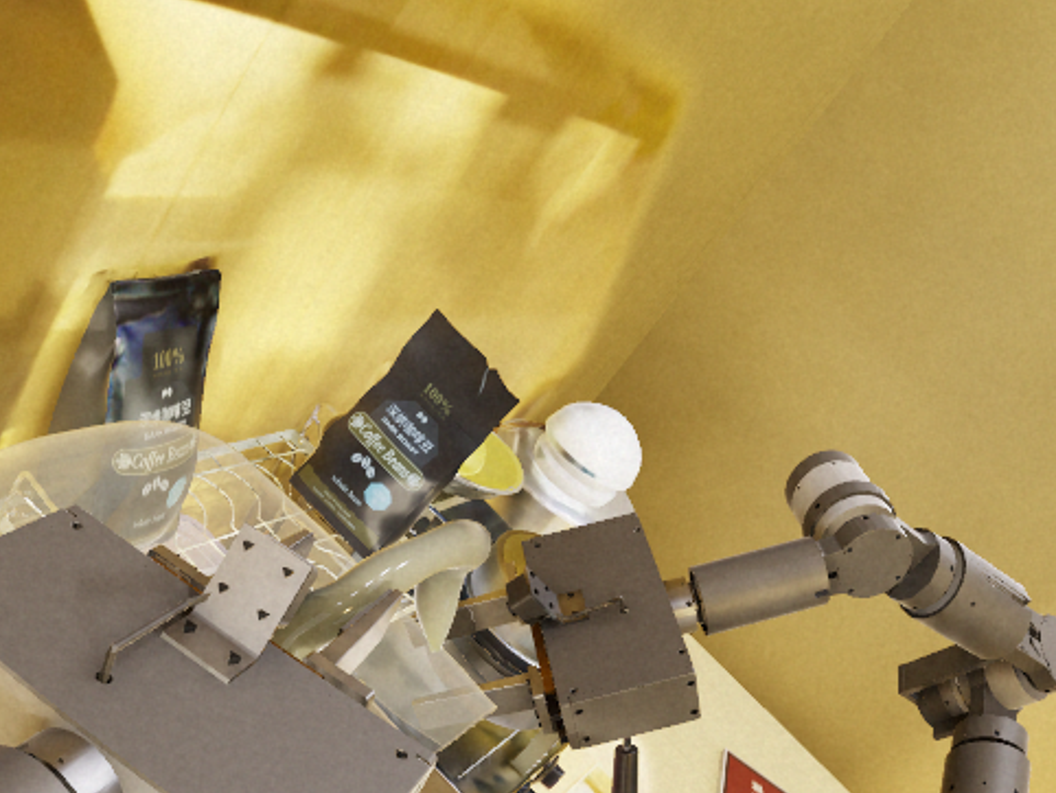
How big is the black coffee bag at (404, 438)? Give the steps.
True span ≈ 21.7 cm
Edges: (326, 518), (484, 357)
Span in the image = sqrt((484 - 326)^2 + (518 - 357)^2) = 226 px
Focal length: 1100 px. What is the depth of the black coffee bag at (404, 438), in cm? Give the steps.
Distance = focal length * true span / span in the image = 1100 * 21.7 / 226 = 105.6 cm
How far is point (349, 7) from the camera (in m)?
0.692
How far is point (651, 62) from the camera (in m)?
1.099
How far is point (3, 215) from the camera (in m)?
0.597
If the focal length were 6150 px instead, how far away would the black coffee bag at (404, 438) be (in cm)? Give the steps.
Distance = focal length * true span / span in the image = 6150 * 21.7 / 226 = 590.5 cm
